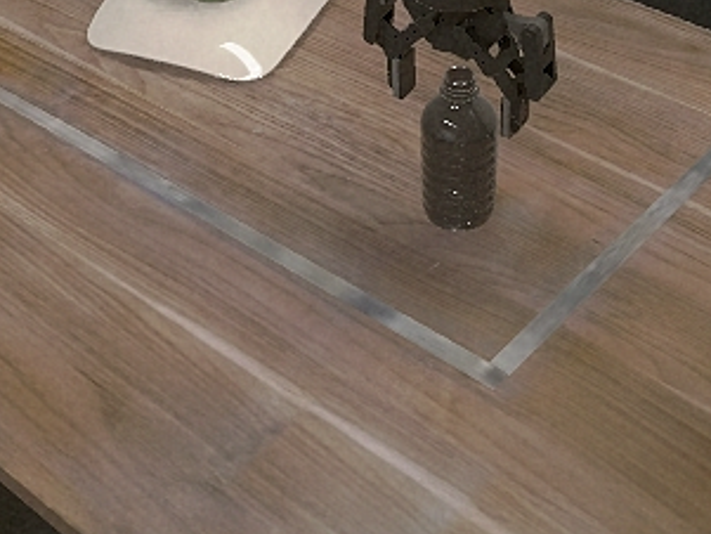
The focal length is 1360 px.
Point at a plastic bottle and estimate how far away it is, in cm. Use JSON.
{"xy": [457, 152], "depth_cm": 101.1}
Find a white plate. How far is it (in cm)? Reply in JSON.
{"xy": [157, 10], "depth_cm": 129.8}
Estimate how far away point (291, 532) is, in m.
0.872
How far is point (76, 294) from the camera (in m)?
1.052
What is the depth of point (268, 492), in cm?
89.7
